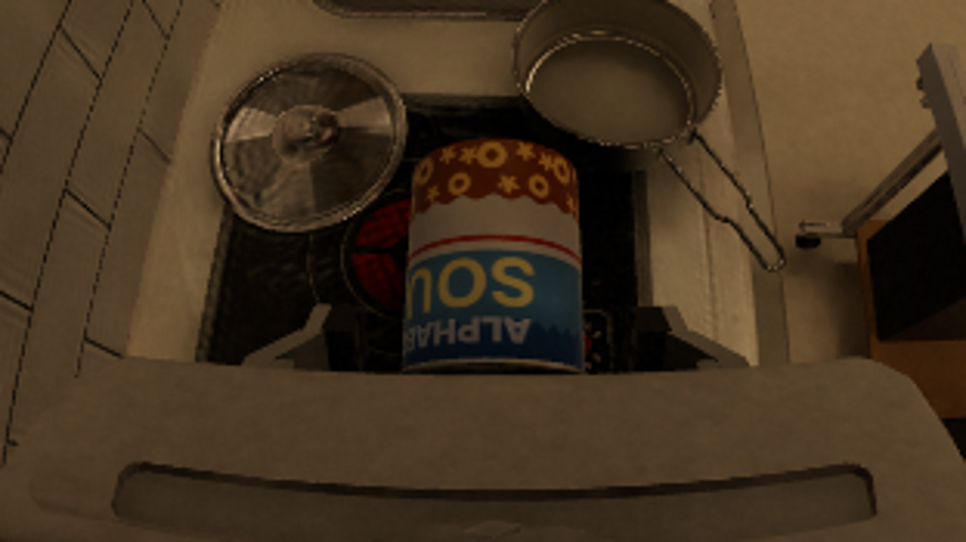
Would you say the round metal container at 645,60 is less than 14cm from the gripper's fingertips? Reply YES or NO. NO.
Looking at the image, how far left or right of the fingertips is the silver pot lid? I need it in centimeters. Tell me briefly. Estimate: 7.4cm to the left.
What side-to-side motion aligns the claw with the point at 382,97? I need it in centimeters. Tell me briefly. 5.5cm to the left, more or less.
As the gripper's camera sees it, which way, up or down, to aim at the silver pot lid? Answer in a sentence. Go up.
